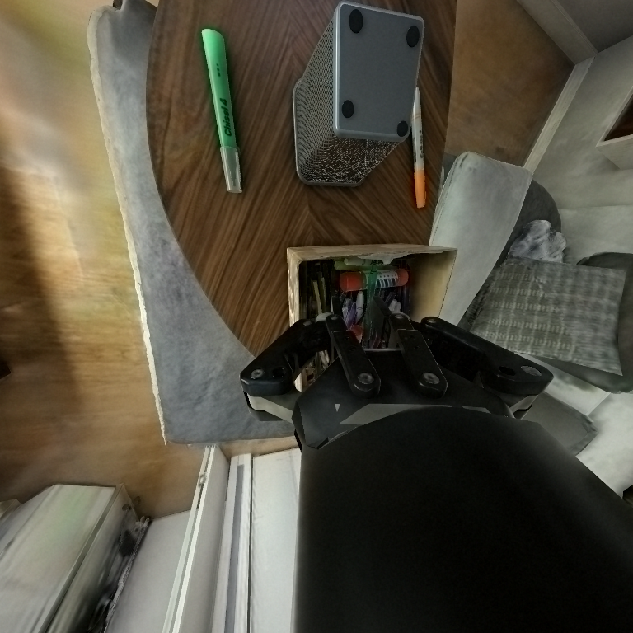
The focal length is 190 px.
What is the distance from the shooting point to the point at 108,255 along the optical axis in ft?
3.152

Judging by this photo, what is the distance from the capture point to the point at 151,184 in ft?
1.846

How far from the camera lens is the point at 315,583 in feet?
0.106

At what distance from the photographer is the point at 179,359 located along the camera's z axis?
822mm

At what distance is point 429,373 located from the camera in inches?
2.98

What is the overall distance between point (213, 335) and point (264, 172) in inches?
28.38

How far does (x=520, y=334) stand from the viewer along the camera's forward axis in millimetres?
896

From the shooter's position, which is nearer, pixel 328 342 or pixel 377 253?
pixel 328 342

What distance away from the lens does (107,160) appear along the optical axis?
82.8 cm

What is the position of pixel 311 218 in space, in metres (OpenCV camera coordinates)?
(-0.007, -0.142, 0.271)

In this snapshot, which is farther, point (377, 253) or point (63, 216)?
point (63, 216)

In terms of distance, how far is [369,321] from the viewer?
11.16 inches

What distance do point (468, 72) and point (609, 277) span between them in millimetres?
1302

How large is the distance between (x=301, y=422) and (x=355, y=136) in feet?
0.692

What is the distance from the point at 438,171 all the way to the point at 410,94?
18.5 cm

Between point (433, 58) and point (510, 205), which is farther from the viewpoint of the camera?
point (510, 205)

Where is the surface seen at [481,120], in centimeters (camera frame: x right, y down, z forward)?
(104.4, -123.7, 118.8)
